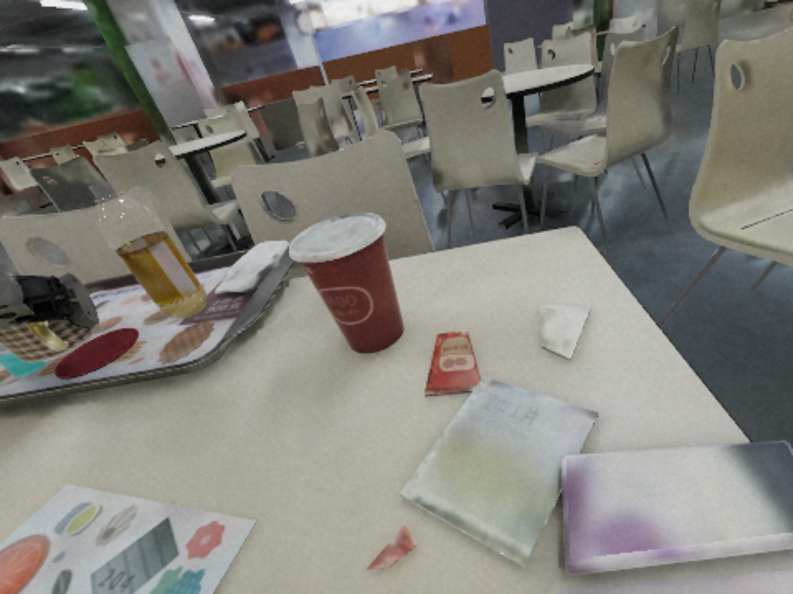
Of the chair at column 780, row 104 and the red paper cup at column 367, row 311, which sits deeper in the scene?
The chair.

Which one is more distant from the lens: the flat rectangular box at column 660, row 489 or the clear tea bottle at column 119, row 221?
The clear tea bottle.

The white napkin at column 255, row 263 and the small white tissue at column 565, row 334: which one is nearer to the camera?
The small white tissue.

Measure the clear tea bottle at column 119, row 221 to the small white tissue at column 565, row 334, straight line. (in cm)
51.0 cm.

So how far is the chair at column 780, row 104 from the flat square packet at column 506, row 441, in cm?
132.1 cm.

Estimate the red paper cup at column 367, row 311's real width, not how big it looks in the image. (in cm)
6.6 cm.

